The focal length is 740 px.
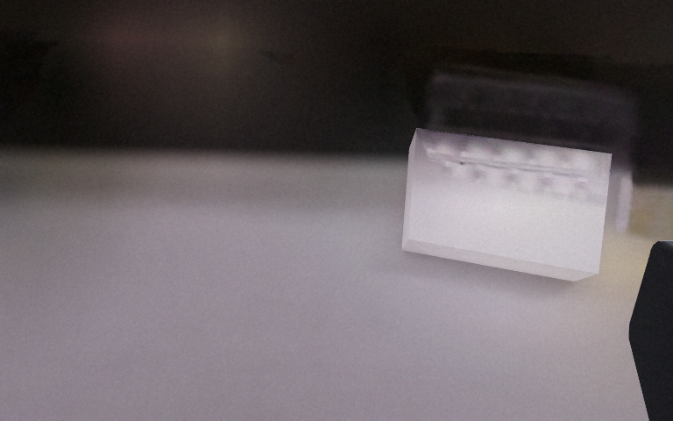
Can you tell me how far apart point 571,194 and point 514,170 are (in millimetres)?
78

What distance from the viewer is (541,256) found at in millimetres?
932

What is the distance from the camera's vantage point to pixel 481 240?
0.94 meters

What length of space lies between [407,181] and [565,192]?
0.21 meters

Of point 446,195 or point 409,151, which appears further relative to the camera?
point 409,151

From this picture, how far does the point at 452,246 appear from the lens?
3.064 feet

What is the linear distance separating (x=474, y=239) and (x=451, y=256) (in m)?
0.08

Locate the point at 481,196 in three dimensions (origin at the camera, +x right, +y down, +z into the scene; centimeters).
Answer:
(18.7, -1.9, 94.7)

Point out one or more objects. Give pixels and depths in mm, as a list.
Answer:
- white rectangular box [492,181]: 950 mm

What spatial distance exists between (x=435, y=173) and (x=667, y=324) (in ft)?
2.89

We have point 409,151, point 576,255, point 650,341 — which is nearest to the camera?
point 650,341

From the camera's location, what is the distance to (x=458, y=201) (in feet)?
3.10

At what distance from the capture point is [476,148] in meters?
0.96

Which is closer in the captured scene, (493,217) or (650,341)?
(650,341)

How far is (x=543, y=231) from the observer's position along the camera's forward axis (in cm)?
93.8

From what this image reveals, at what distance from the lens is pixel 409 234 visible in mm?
937

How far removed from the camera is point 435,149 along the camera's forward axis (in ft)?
3.15

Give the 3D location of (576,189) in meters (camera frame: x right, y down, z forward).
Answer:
(0.309, -0.028, 0.948)
